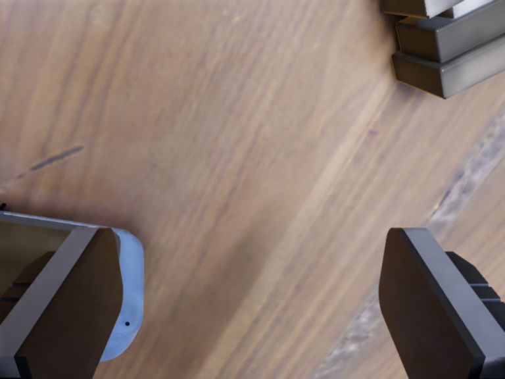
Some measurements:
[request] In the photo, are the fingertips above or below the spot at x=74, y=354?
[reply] Above
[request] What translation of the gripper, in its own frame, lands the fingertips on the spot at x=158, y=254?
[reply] Left by 4.4 cm / down by 5.8 cm / forward by 9.1 cm
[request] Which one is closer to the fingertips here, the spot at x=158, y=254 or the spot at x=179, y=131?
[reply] The spot at x=179, y=131
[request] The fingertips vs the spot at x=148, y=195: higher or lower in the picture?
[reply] Lower
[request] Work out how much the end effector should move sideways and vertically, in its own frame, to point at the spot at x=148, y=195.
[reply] Left by 4.5 cm / down by 2.6 cm
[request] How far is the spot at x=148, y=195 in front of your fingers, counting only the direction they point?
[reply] 8.9 cm
